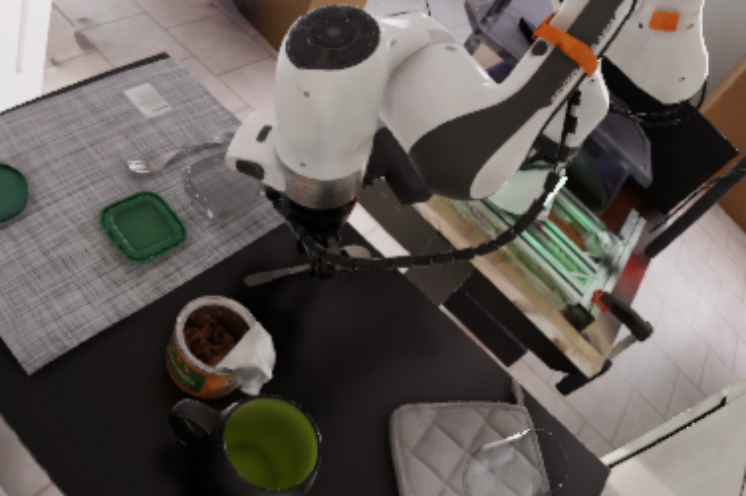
Not the length, the width: how wide is the opened orange can located at x=239, y=368?
a. 310 mm b. 180 mm c. 105 mm
c
If you stretched a string from the clear stemless glass located at x=532, y=459 straight to the opened orange can located at x=239, y=368, how long would it be?
a. 339 mm b. 167 mm c. 688 mm d. 82 mm
a
What distance is the grey woven placemat located at x=68, y=155 from the camera at?
a. 325 mm b. 689 mm
b
How far does the opened orange can located at x=239, y=368 lie from the point of view of this shot?
a. 550 mm b. 1005 mm c. 1835 mm d. 301 mm
a
